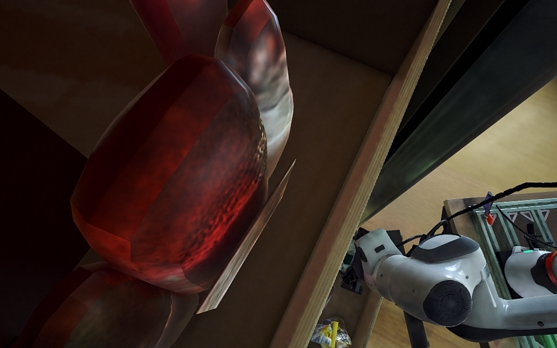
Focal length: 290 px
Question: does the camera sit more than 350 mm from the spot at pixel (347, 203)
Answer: No.

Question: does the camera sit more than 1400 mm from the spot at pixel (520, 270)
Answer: No.

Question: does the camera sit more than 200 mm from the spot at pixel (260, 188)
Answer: No.

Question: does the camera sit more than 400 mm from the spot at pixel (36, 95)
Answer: No.

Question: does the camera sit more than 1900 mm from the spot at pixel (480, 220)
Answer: No.

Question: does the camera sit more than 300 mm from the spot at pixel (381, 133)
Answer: No.

